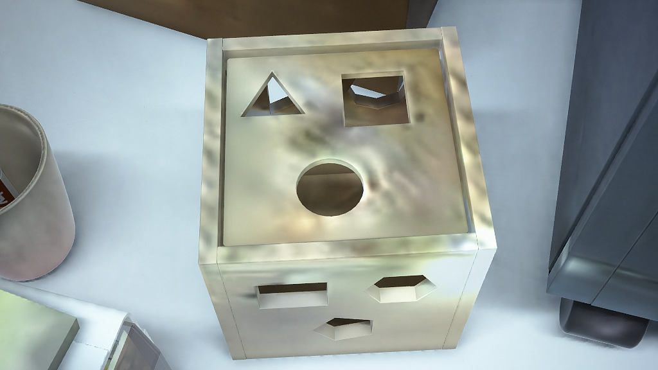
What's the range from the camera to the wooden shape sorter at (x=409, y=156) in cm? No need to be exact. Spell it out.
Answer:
Thirty-nine centimetres
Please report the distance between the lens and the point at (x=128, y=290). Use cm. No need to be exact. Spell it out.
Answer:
Fifty centimetres
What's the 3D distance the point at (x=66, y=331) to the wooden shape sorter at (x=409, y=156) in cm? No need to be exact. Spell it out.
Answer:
Eighteen centimetres
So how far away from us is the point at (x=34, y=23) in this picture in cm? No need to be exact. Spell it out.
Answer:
Sixty-three centimetres
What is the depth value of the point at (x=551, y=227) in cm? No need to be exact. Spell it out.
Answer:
Fifty-two centimetres
